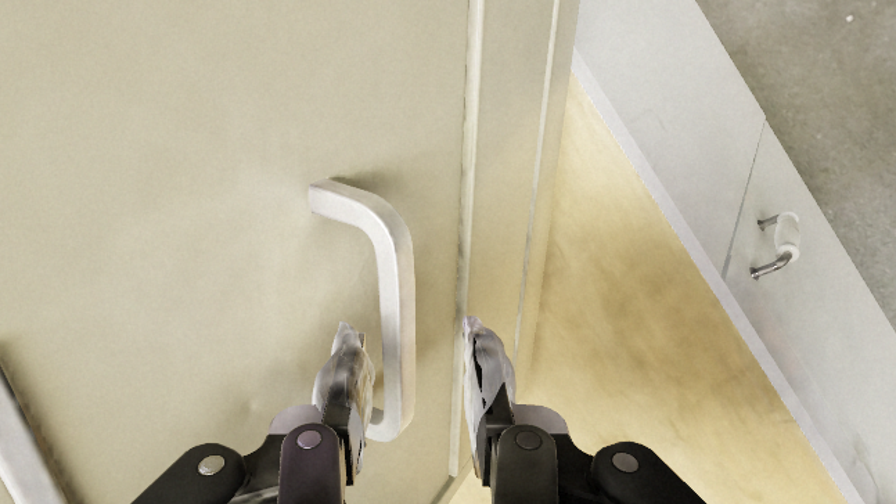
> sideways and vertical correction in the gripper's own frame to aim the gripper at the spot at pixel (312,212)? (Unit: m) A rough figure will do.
0.03 m to the left / 0.04 m up.
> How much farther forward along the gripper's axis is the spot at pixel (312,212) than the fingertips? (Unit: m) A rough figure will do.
0.01 m.
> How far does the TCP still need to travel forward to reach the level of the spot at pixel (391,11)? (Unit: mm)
47 mm.
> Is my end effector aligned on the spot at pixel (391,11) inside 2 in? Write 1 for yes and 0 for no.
0
